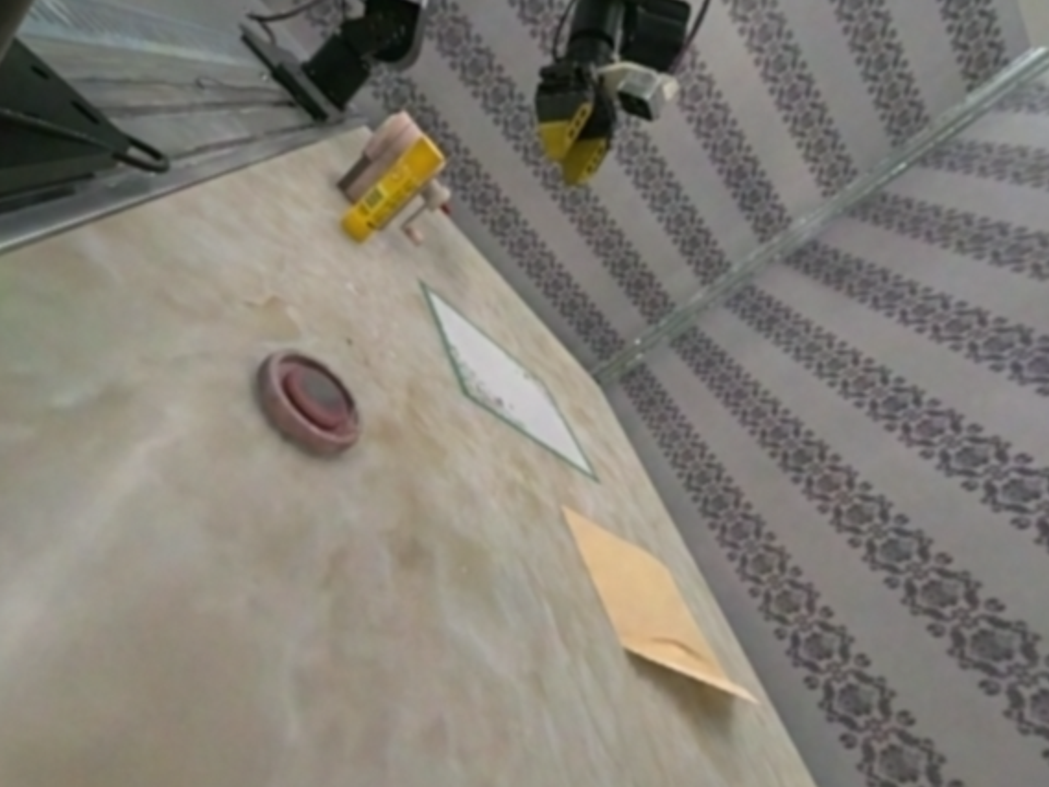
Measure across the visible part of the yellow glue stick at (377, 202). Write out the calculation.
True span ~ 7.0 cm
Opposite edges: (347, 233), (409, 171)
Span in the image = sqrt((409 - 347)**2 + (233 - 171)**2) = 88 px
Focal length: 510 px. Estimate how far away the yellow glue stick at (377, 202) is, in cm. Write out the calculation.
Distance from the camera = focal length * true span / span in the image = 510 * 7.0 / 88 = 40.6 cm
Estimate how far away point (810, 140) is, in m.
0.973
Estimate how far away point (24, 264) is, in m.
0.156
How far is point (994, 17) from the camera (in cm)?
88.3
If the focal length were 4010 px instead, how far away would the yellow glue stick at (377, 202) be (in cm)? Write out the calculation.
Distance from the camera = focal length * true span / span in the image = 4010 * 7.0 / 88 = 319.0 cm
